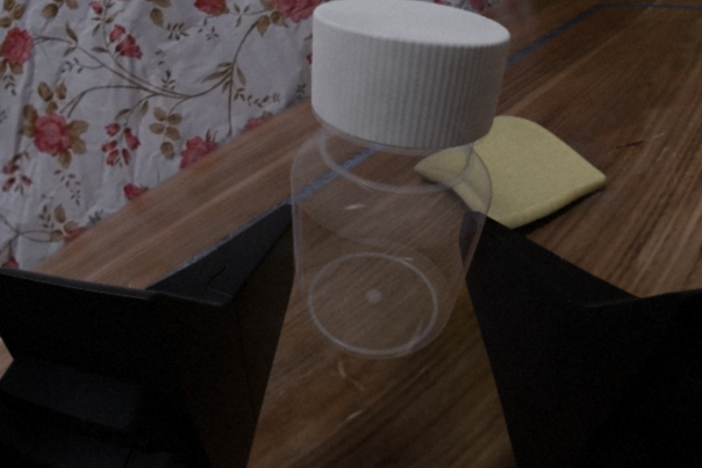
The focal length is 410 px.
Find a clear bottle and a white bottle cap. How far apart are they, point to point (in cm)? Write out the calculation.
Clear bottle: at (362, 213), depth ≈ 7.4 cm
White bottle cap: at (389, 60), depth ≈ 5.9 cm
Offset in the image plane ≈ 2.4 cm
Depth offset = 7.4 − 5.9 = 1.5 cm
Total distance = √(offset in the image plane² + depth offset²) = √(2.4² + 1.5²) = 2.8 cm
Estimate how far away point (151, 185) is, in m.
0.533
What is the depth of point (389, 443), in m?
0.130
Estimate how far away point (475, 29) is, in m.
0.066
